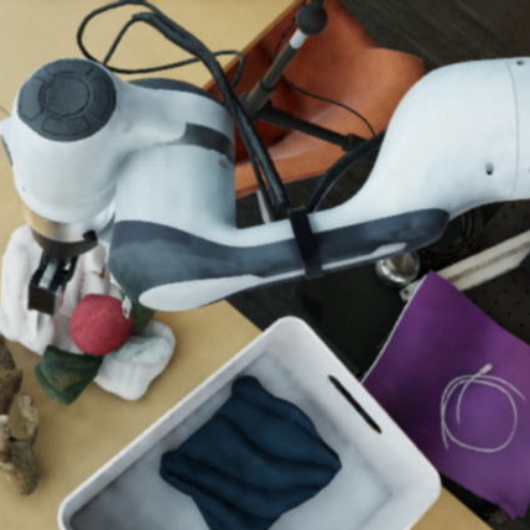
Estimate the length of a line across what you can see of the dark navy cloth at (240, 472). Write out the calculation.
Actual size ≈ 18.7 cm
Edges: (200, 513), (302, 411)
Size in the image = sqrt((302 - 200)^2 + (513 - 411)^2) = 144 px
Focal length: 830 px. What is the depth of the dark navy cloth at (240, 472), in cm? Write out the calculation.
Depth = focal length * actual size / size in the image = 830 * 18.7 / 144 = 107.8 cm
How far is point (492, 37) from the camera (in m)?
2.43
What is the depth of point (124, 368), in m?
1.10
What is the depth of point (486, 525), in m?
1.16
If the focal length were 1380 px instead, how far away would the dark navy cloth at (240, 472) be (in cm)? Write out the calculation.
Depth = focal length * actual size / size in the image = 1380 * 18.7 / 144 = 179.2 cm
